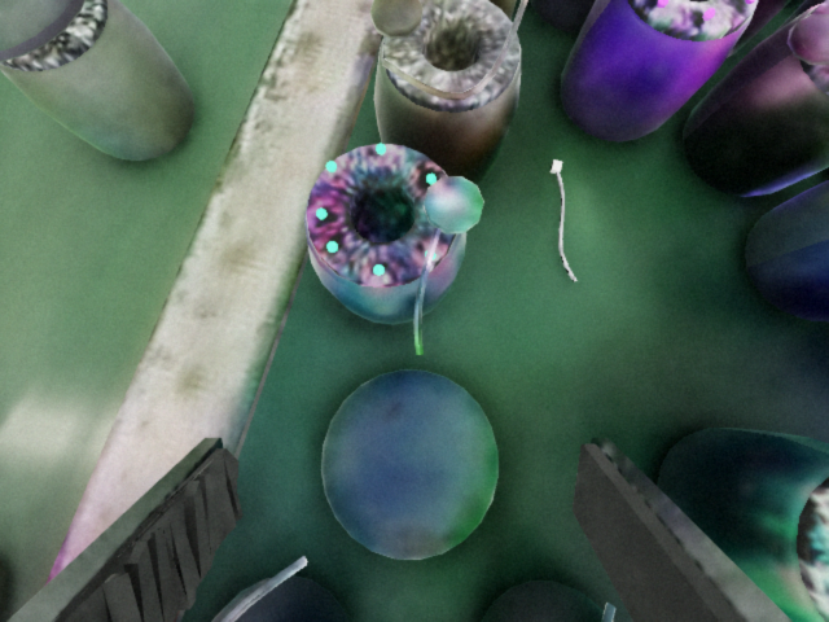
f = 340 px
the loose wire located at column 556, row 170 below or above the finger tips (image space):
above
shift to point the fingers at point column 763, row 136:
right: 12.4cm and up: 8.8cm
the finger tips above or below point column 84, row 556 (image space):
above
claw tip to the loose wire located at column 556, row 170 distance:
13.4cm
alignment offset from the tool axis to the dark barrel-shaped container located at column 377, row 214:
left: 0.9cm and up: 6.1cm
